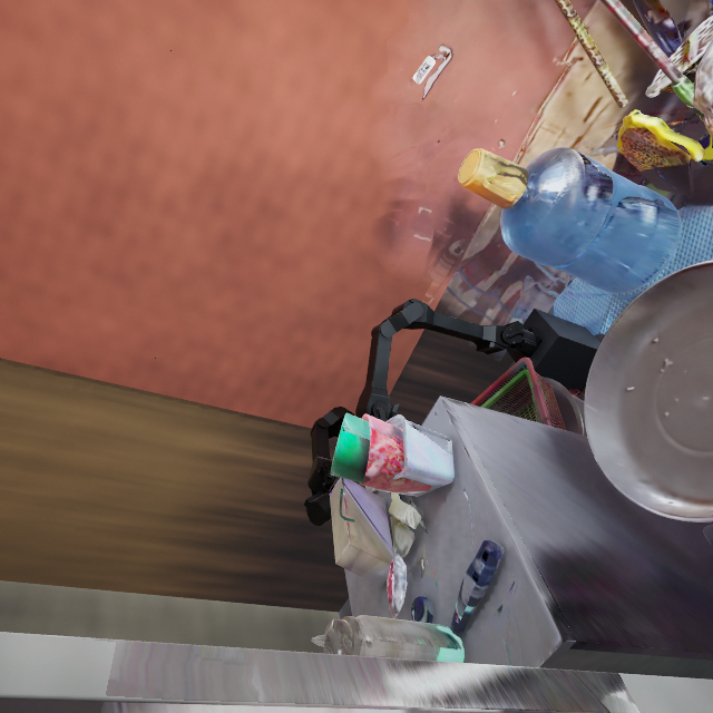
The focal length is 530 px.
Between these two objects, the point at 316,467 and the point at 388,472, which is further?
the point at 316,467

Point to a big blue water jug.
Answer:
(608,222)

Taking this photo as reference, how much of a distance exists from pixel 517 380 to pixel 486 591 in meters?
0.657

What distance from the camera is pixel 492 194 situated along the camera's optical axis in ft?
3.943

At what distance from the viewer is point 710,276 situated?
78.6 cm

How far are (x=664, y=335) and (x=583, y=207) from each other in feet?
1.368

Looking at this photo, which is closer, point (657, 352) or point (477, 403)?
point (657, 352)

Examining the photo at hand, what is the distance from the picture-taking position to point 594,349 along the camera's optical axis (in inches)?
53.25

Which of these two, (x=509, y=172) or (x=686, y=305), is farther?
(x=509, y=172)

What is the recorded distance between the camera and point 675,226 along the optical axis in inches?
49.37

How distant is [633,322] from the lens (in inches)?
35.07

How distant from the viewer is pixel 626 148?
4.244 feet

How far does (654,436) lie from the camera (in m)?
0.825

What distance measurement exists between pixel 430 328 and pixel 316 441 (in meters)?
0.420

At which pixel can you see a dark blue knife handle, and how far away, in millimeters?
(477, 568), 655 millimeters

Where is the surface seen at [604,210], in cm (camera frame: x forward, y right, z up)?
(117.4, 54.9, 32.4)

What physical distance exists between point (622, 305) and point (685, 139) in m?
0.410

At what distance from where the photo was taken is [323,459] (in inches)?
51.91

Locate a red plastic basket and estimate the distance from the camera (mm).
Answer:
(539,393), 1129 mm

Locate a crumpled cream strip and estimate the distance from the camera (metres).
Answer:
[409,518], 0.835 metres

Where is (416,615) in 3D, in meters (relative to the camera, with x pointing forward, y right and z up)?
(0.769, 0.086, -0.375)
